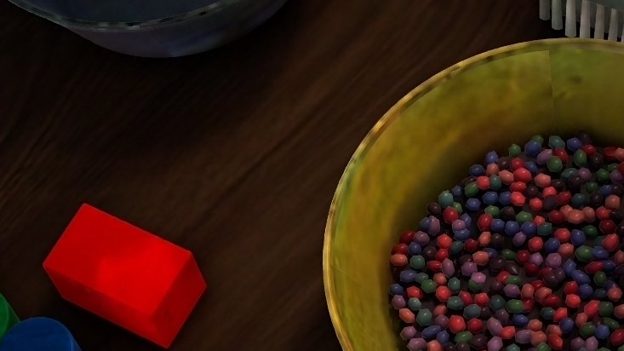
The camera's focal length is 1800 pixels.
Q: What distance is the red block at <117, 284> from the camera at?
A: 69.9 centimetres
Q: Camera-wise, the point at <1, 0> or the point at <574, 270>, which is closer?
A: the point at <574, 270>
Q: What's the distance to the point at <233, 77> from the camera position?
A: 77.6 centimetres
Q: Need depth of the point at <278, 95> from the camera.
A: 76.8 centimetres
